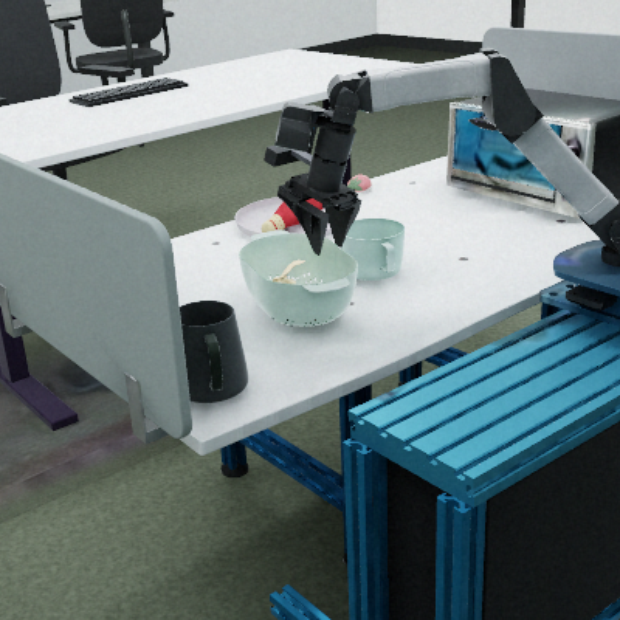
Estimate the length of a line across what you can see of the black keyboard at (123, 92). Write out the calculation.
Real span ≈ 36.7 cm
Edges: (71, 103), (184, 81)
Span in the image = √((184 - 71)² + (103 - 81)²) = 115 px
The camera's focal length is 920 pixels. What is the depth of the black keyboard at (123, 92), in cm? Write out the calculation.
Distance = focal length × real span / span in the image = 920 × 36.7 / 115 = 293.6 cm
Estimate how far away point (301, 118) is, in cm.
144.6
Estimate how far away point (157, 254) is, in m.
1.17
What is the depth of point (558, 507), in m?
1.29
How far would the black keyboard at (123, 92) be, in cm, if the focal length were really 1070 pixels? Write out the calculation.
Distance = focal length × real span / span in the image = 1070 × 36.7 / 115 = 341.5 cm
